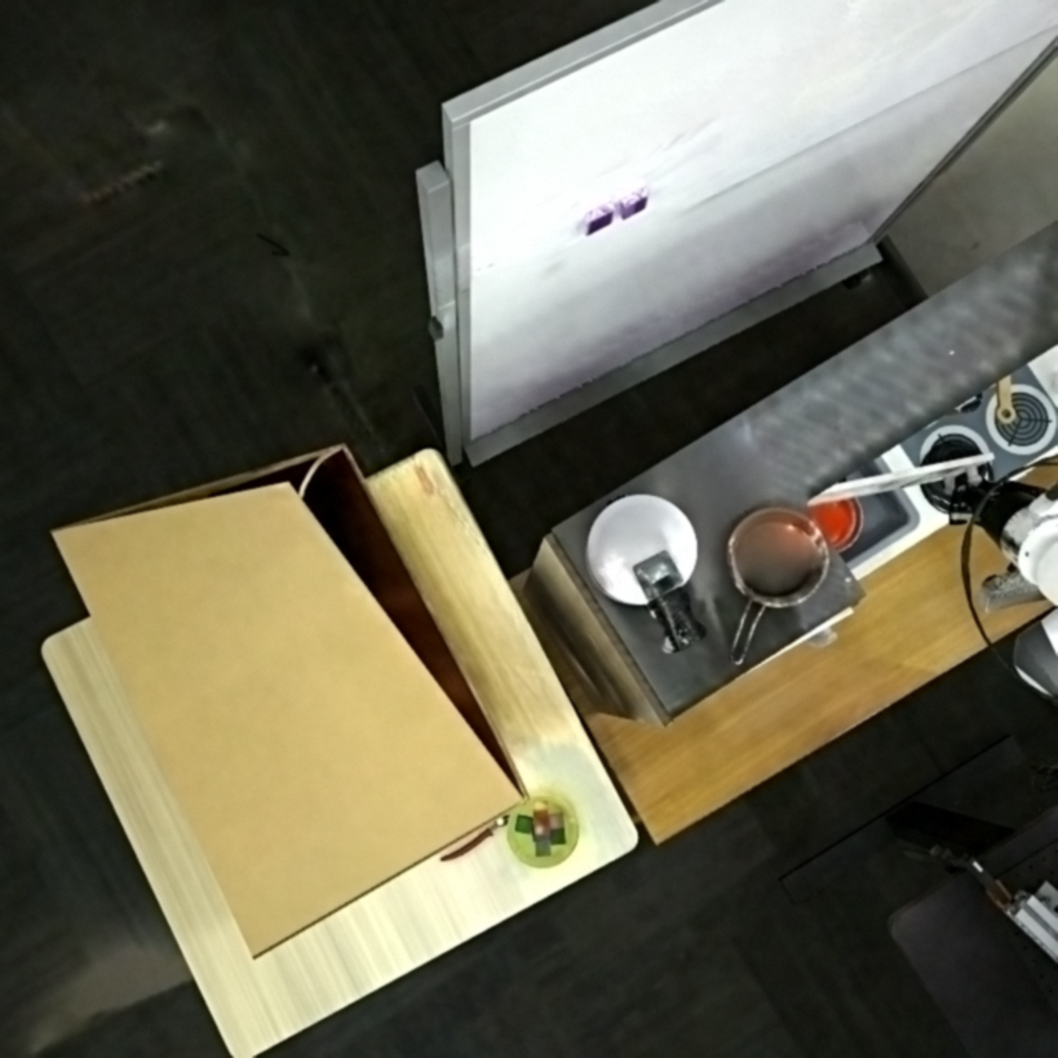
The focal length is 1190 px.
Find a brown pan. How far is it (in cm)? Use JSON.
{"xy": [772, 544], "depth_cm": 154.0}
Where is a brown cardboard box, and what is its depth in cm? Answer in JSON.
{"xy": [276, 664], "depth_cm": 170.6}
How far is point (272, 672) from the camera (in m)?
1.704
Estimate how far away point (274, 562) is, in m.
1.725
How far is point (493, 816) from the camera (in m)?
1.689
